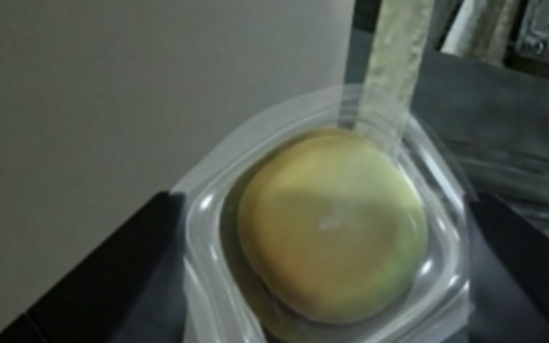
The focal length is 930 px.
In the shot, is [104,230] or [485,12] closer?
[104,230]

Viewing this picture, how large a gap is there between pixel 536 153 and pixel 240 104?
3.346 ft

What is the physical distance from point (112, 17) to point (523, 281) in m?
0.183

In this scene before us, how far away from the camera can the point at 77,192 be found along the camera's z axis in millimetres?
271

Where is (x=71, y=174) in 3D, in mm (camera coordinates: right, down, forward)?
(-57, 1, 264)

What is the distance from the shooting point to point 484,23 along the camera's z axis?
189.3 centimetres

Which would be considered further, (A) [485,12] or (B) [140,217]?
(A) [485,12]

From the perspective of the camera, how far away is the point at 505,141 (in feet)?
4.457

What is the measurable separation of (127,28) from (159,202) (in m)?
0.158

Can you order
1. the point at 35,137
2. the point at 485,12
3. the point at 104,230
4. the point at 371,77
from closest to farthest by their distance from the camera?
the point at 35,137, the point at 104,230, the point at 371,77, the point at 485,12

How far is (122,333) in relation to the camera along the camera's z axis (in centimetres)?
9.4

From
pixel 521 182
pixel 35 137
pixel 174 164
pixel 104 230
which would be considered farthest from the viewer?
pixel 521 182

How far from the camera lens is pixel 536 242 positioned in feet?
0.364

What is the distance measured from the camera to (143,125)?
304mm

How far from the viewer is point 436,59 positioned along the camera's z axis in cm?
156.9

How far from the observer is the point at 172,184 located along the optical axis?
0.347m

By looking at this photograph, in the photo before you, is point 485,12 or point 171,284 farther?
point 485,12

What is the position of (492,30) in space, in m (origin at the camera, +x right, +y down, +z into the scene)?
(0.440, -0.284, 1.873)

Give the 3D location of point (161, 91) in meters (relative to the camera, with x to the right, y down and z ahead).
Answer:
(-0.038, -0.027, 0.311)

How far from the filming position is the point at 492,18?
6.276ft

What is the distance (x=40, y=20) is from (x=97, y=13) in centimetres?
2.9

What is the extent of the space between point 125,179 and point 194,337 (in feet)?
0.495

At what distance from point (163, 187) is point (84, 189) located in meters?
0.065
